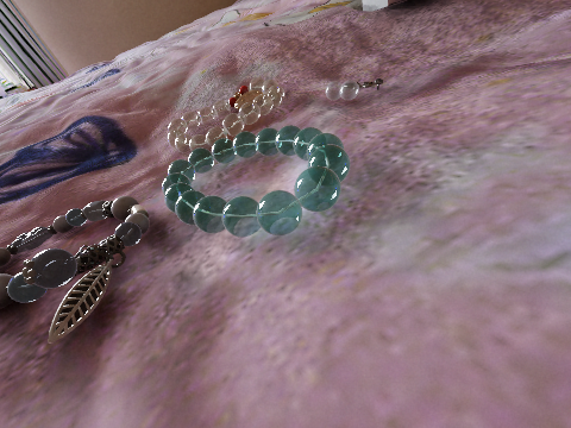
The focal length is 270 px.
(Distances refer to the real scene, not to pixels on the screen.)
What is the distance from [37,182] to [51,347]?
144mm

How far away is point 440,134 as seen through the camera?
0.074m

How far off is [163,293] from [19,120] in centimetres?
55.0

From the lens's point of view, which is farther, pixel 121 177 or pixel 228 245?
pixel 121 177

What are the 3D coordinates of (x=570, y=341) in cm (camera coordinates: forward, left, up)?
(2.9, -2.7, -1.2)

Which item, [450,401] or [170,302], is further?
[170,302]

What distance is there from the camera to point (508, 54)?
0.366ft

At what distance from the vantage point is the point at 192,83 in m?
0.209

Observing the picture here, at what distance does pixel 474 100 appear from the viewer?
83 mm

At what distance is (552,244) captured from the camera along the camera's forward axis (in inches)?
1.50

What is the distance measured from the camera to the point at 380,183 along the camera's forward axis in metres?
0.068

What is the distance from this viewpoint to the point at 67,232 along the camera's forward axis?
0.326 ft

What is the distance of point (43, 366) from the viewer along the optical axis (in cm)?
5.1

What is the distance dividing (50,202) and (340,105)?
14.9cm

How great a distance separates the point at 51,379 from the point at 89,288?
18mm

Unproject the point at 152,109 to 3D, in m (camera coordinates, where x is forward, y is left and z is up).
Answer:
(0.205, 0.109, 0.084)

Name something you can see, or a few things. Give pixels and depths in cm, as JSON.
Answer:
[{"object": "grey bead bracelet", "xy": [27, 290], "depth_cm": 6.4}, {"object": "teal bead bracelet", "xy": [245, 221], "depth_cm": 6.6}, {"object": "white bead bracelet", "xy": [258, 101], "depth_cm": 13.2}, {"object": "white bead earring", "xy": [351, 92], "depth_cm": 11.7}]

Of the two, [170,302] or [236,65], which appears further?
[236,65]
